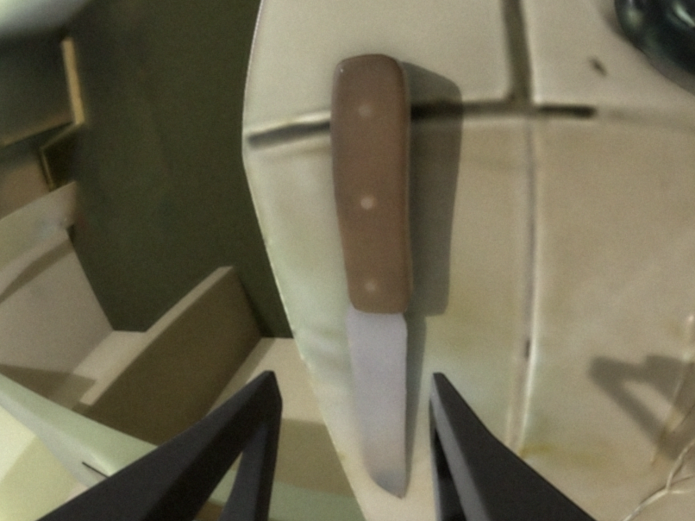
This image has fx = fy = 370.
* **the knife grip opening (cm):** 3.2
